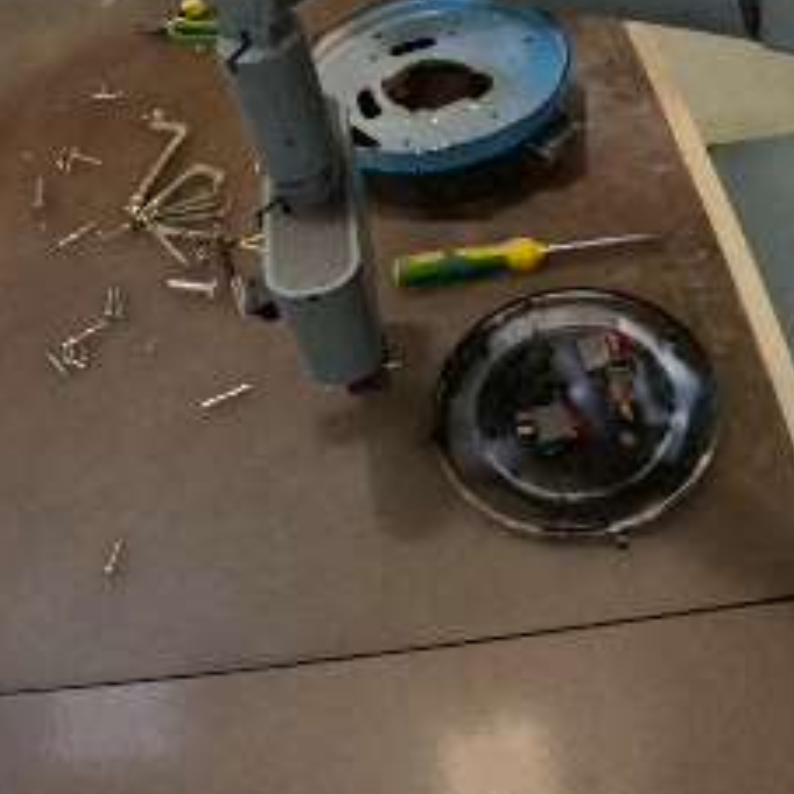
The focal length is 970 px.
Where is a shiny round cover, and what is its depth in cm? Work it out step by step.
Location: (547, 494)
Endpoints: (435, 384), (716, 440)
Size in pixels = √((716 - 435)² + (440 - 384)²) = 287 px
Real size ≈ 19.6 cm
Depth = focal length × real size / size in pixels = 970 × 19.6 / 287 = 66.2 cm
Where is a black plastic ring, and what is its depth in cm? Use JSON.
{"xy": [547, 138], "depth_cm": 71.8}
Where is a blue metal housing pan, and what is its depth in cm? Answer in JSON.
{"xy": [512, 89], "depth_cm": 74.5}
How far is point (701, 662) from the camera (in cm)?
55.0
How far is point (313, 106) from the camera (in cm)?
43.3
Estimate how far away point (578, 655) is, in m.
0.566
